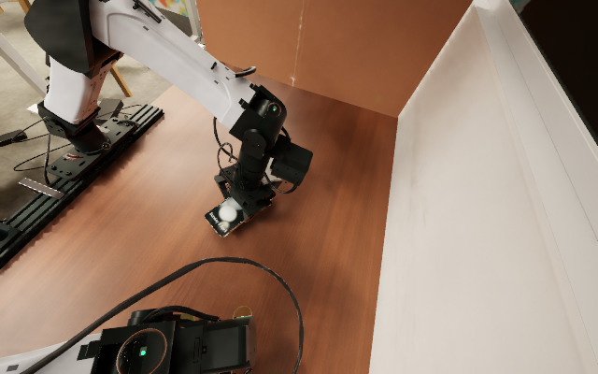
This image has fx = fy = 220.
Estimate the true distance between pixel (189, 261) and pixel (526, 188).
568 millimeters.
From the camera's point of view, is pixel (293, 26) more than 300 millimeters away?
Yes.
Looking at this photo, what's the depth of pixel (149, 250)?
475 millimeters.
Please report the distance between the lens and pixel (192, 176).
585 millimeters.
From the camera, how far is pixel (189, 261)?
474 millimeters.
